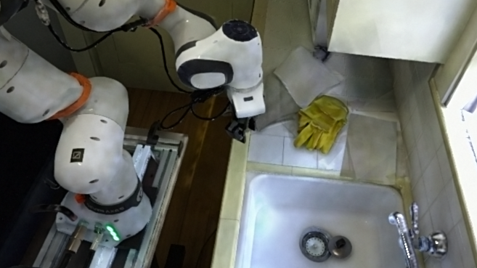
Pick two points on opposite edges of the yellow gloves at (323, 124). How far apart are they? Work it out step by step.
True size ~ 14.7 cm
Edges: (298, 118), (341, 128)
Size in the image = sqrt((341 - 298)**2 + (128 - 118)**2) = 44 px
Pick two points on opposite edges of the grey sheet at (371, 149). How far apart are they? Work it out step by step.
True size ~ 16.5 cm
Edges: (345, 145), (396, 153)
Size in the image = sqrt((396 - 345)**2 + (153 - 145)**2) = 52 px
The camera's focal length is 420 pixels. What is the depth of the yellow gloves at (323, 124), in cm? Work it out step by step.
Distance from the camera = focal length * true size / size in the image = 420 * 14.7 / 44 = 140.3 cm
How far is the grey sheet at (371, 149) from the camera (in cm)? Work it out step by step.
Distance from the camera = focal length * true size / size in the image = 420 * 16.5 / 52 = 133.3 cm
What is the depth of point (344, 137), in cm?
139.9
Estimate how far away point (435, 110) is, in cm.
117.3
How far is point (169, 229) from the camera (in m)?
2.076
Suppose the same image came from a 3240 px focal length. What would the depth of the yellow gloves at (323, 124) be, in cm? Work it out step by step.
Distance from the camera = focal length * true size / size in the image = 3240 * 14.7 / 44 = 1082.5 cm
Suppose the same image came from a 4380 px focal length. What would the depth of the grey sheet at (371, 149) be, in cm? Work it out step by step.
Distance from the camera = focal length * true size / size in the image = 4380 * 16.5 / 52 = 1389.8 cm
